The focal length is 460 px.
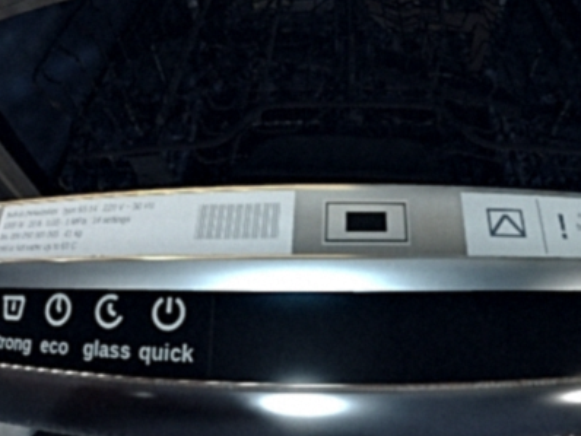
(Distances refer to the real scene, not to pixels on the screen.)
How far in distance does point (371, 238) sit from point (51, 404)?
10.5 cm

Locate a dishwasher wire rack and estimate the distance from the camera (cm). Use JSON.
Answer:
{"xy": [396, 162], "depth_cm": 39.3}

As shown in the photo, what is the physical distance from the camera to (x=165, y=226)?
5.69 inches

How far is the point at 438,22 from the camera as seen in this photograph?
0.52 m

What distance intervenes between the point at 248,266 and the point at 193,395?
0.119 ft

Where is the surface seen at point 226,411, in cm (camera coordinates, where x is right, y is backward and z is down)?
(-1.7, -10.6, 4.7)

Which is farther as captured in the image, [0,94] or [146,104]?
[146,104]

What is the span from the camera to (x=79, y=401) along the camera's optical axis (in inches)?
4.39

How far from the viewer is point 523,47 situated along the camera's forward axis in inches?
24.25

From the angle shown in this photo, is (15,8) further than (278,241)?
Yes

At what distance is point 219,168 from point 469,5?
1.822ft

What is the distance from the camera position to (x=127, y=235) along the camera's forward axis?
0.475ft

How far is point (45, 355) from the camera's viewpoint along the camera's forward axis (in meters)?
0.12

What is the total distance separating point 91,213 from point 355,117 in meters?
0.25

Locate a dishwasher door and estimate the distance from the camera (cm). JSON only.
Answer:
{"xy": [164, 282], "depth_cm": 12.0}

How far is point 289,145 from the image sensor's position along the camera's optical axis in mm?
387

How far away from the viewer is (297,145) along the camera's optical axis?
38.7 centimetres

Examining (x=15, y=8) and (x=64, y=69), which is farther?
(x=64, y=69)

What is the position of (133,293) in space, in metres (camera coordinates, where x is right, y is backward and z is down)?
(-0.044, -0.122, 0.020)
